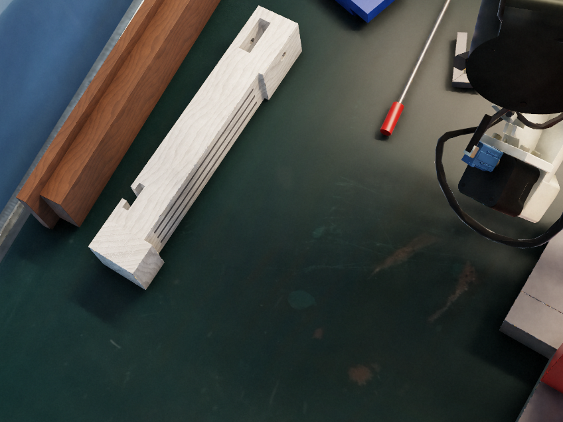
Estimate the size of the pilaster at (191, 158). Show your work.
Actual size ≈ 24.2 cm
Opposite edges: (114, 271), (287, 18)
Size in the image = √((287 - 114)² + (271 - 18)²) = 306 px
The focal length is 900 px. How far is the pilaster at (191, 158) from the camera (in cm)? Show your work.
Depth = focal length · actual size / size in the image = 900 · 24.2 / 306 = 71.2 cm
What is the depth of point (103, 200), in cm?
72.9
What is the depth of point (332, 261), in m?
0.678
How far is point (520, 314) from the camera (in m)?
0.611
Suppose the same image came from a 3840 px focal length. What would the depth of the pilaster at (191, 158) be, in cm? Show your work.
Depth = focal length · actual size / size in the image = 3840 · 24.2 / 306 = 303.7 cm
